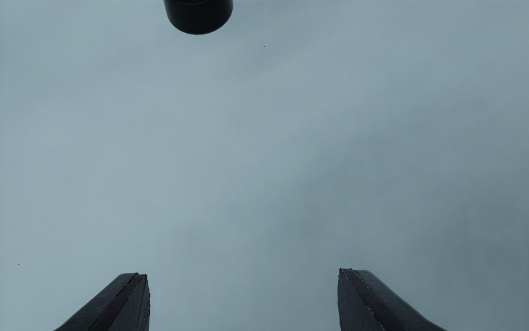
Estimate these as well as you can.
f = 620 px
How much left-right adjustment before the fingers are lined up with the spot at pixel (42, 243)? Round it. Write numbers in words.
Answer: left: nine centimetres
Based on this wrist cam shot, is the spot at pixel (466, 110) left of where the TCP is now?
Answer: nope
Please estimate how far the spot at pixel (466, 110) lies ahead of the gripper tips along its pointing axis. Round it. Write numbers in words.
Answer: twelve centimetres
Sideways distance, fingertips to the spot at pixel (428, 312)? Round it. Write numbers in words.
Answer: right: seven centimetres
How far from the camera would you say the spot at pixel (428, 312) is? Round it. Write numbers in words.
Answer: twenty-three centimetres
